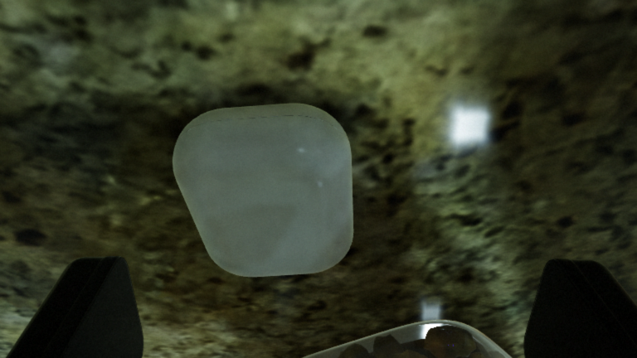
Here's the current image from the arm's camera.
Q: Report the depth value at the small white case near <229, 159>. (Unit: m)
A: 0.109 m
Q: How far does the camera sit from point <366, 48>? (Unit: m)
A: 0.112 m
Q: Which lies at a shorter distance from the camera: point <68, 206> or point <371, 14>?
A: point <371, 14>
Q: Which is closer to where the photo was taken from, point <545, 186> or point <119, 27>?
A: point <119, 27>
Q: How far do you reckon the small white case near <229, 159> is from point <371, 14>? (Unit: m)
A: 0.045 m
